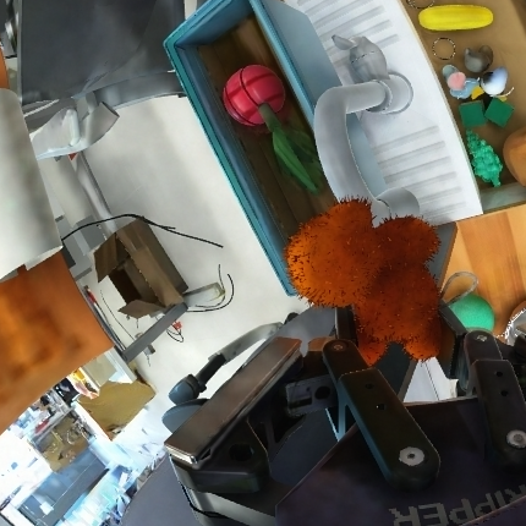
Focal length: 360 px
<question>Give the depth of the yellow rounded cylinder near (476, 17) relative to the camera.</question>
<answer>Depth: 31.9 cm.</answer>
<question>Give the depth of the toy near (251, 96) relative to the camera.</question>
<answer>Depth: 25.1 cm.</answer>
<question>Give the depth of the green toy near (486, 170) relative to the camera.</question>
<answer>Depth: 41.6 cm.</answer>
<question>Tell me how to nudge the arm so it's aiming right at the yellow rounded cylinder.</question>
<answer>Move 14.9 cm to the right and 25.2 cm up to align with the yellow rounded cylinder.</answer>
<question>The green toy near (486, 170) — how much sideways and how much up or down to line up?</question>
<answer>Shift 18.0 cm to the right and 6.4 cm up.</answer>
<question>Could you tell me how far to the left or right the toy near (251, 96) is from the fingers?</question>
<answer>Best guess: 8.5 cm to the left.</answer>
<question>In the gripper frame, how far must I translate up or down so I'm aligned with the toy near (251, 96)?</question>
<answer>You need 12.1 cm up.</answer>
